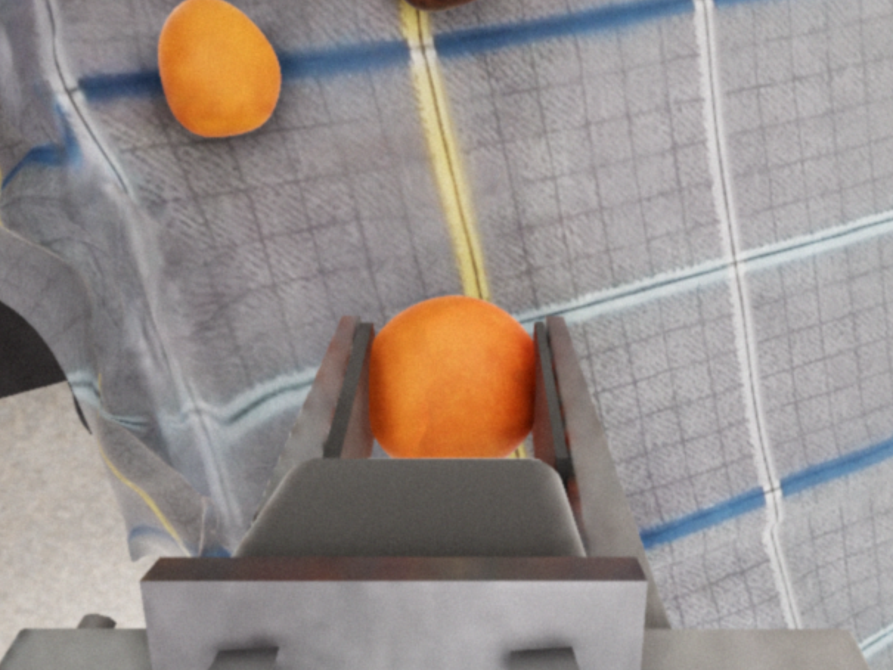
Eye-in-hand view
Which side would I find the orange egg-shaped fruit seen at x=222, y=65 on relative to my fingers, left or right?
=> Confirmed: left.
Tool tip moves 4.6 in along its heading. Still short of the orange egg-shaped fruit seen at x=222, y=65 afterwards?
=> no
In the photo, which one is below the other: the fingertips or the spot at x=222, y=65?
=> The fingertips appear below the spot at x=222, y=65 in the photo.
